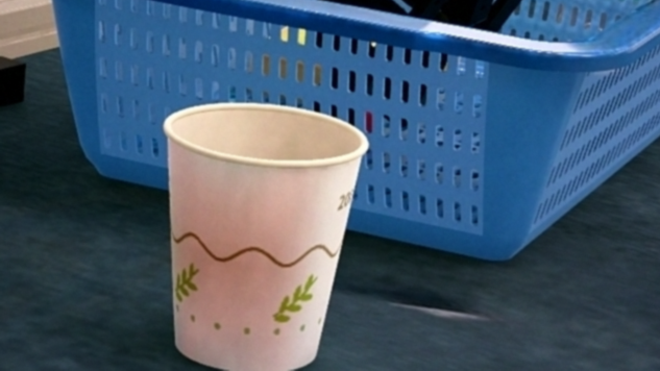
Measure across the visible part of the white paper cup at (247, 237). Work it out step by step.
True span ≈ 6.0 cm
Edge pixels: (170, 237), (343, 237)
Span in pixels = 343 - 170 = 173 px
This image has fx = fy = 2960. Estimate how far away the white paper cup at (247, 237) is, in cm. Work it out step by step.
Distance from the camera = focal length · true span / span in pixels = 2960 · 6.0 / 173 = 102.7 cm
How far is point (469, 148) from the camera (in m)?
1.15
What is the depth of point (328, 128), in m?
1.06
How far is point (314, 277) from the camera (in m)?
1.02
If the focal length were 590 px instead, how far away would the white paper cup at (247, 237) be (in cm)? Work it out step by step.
Distance from the camera = focal length · true span / span in pixels = 590 · 6.0 / 173 = 20.5 cm
